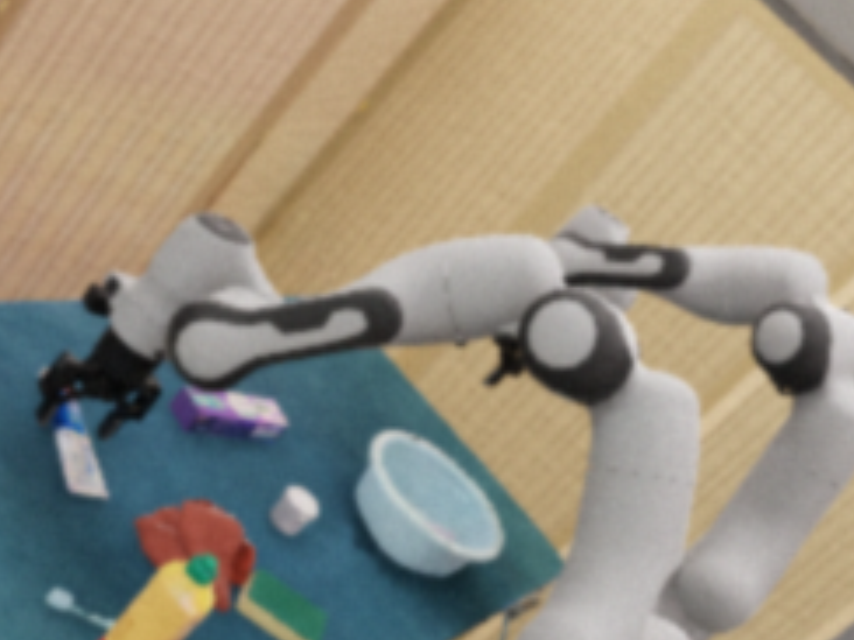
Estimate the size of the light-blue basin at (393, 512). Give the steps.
Actual size: about 21.8 cm
Opposite edges: (371, 458), (475, 563)
Size in the image = sqrt((475 - 371)^2 + (563 - 458)^2) = 148 px
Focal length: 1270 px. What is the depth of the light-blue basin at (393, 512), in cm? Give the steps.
Depth = focal length * actual size / size in the image = 1270 * 21.8 / 148 = 187.1 cm
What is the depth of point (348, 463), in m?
2.03
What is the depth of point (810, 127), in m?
2.39
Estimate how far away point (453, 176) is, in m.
2.69
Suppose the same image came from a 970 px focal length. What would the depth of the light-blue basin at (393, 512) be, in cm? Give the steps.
Depth = focal length * actual size / size in the image = 970 * 21.8 / 148 = 142.9 cm
